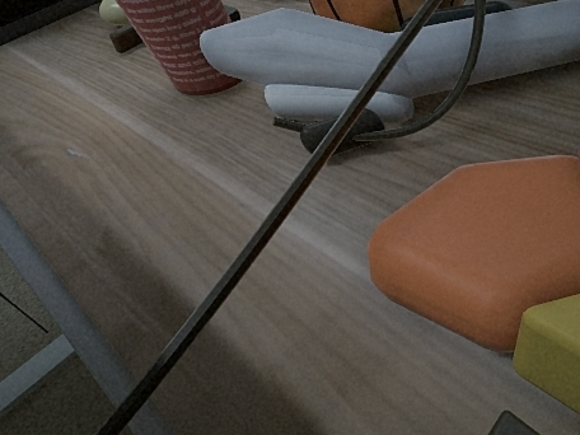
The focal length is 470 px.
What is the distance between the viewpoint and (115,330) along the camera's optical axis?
219 millimetres

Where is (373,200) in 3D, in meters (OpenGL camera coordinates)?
(0.045, 0.009, -0.252)

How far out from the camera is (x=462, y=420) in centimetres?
16.6

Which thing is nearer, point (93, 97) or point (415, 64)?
point (415, 64)

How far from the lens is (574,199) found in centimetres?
18.3

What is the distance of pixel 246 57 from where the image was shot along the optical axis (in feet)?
0.942

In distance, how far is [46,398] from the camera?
40.96 inches

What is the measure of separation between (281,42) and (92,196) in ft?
0.505

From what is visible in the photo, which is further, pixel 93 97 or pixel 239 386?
pixel 93 97

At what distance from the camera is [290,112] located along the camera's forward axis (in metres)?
0.308

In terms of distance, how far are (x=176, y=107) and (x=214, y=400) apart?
245 mm

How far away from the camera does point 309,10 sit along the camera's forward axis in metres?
0.454

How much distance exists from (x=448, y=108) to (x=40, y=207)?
0.259 meters

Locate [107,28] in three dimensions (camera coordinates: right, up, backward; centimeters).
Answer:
(-20.7, 21.4, -52.1)

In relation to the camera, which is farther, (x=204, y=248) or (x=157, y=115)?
(x=157, y=115)

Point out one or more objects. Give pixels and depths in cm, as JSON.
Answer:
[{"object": "orange toy", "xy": [508, 266], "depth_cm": 16.7}]

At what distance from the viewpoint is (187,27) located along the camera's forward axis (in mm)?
314

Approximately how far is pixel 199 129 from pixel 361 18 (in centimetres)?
13.6
